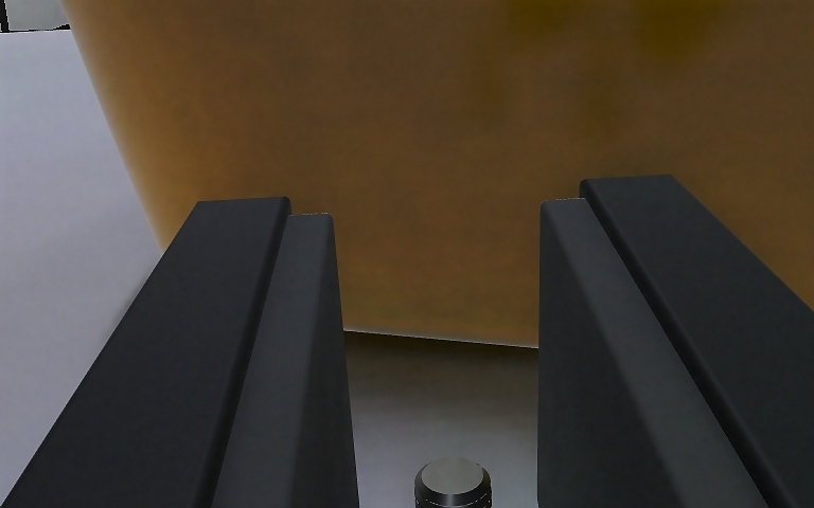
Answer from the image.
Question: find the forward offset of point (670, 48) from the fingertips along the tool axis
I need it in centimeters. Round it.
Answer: 4 cm

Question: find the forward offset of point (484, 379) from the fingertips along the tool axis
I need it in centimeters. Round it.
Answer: 5 cm

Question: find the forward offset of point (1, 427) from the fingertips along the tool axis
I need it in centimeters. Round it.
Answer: 5 cm

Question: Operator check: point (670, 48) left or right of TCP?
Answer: right

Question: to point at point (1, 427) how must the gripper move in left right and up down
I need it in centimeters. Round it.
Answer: left: 6 cm / down: 4 cm

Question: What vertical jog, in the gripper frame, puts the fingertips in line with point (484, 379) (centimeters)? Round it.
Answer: down: 4 cm

